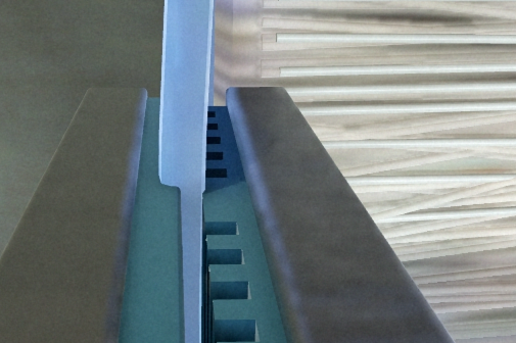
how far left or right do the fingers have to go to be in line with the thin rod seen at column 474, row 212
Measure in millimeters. Looks like 33 mm right.
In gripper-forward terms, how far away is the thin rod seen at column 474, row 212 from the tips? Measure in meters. Roughly 0.009 m.
